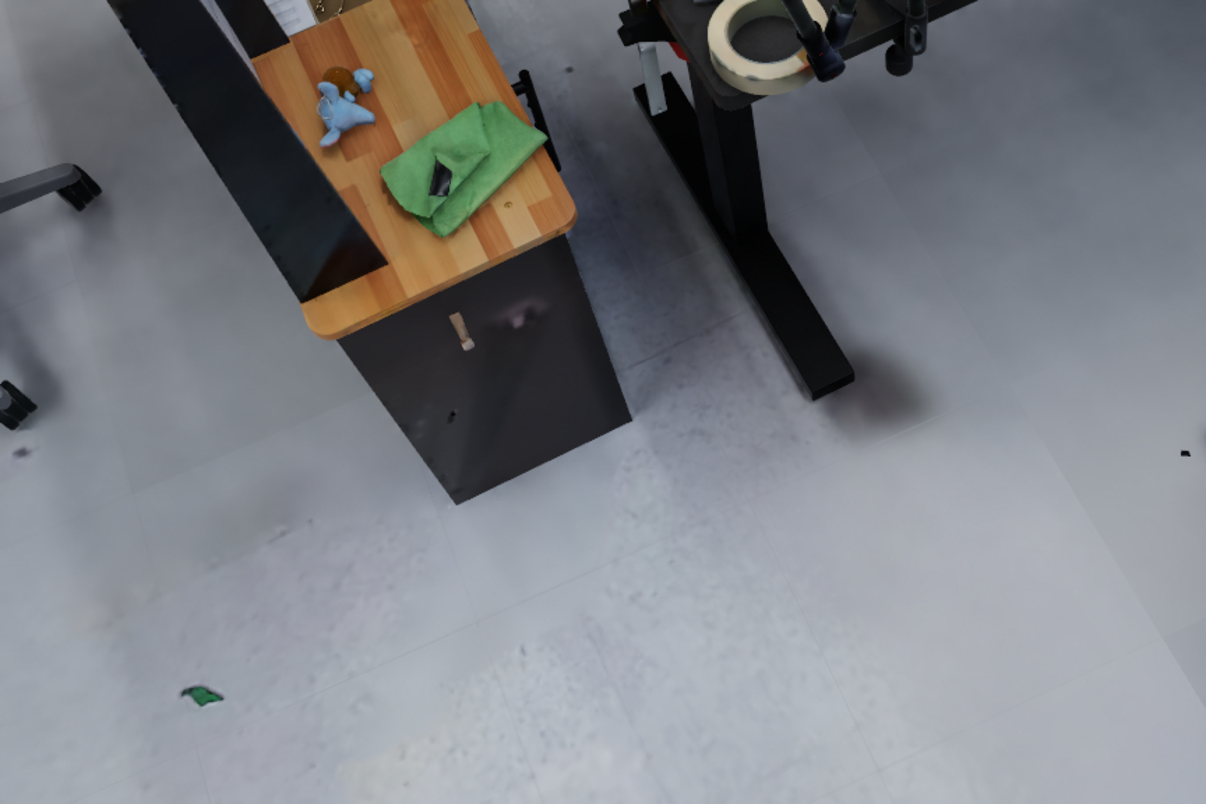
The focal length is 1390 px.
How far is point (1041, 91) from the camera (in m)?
2.152
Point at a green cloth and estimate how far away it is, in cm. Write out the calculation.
Position in the image: (462, 166)
Endpoints: (407, 210), (509, 109)
Size in the image = sqrt((509 - 407)^2 + (210 - 109)^2) = 144 px
Actual size ≈ 16.0 cm
Depth = focal length * actual size / size in the image = 1390 * 16.0 / 144 = 154.4 cm
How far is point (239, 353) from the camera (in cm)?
209.8
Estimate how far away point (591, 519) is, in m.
1.920
